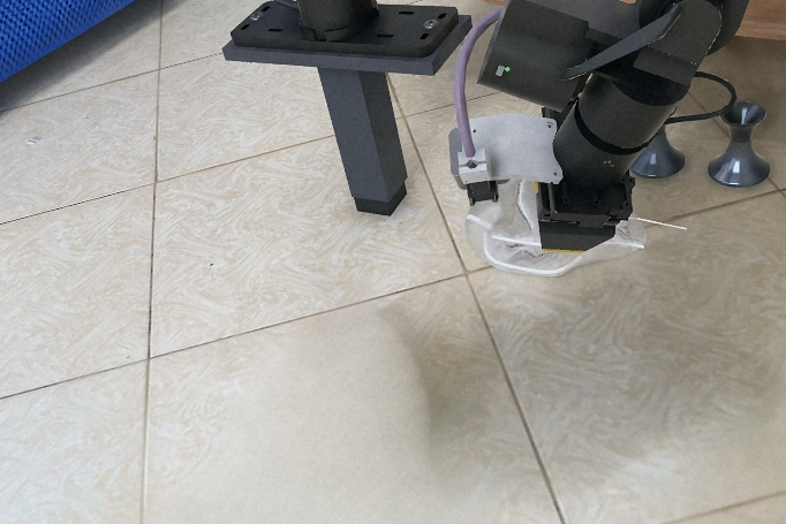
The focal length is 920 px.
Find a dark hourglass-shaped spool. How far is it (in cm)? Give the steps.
Position in the image: (746, 116)
Edge pixels: (739, 101), (739, 187)
Span in the image = 187 - 101 = 86 px
True span ≈ 7.7 cm
Depth = focal length × true span / span in the image = 920 × 7.7 / 86 = 82.4 cm
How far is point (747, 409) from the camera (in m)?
0.647
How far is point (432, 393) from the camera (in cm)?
71.6
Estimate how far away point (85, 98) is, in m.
1.233
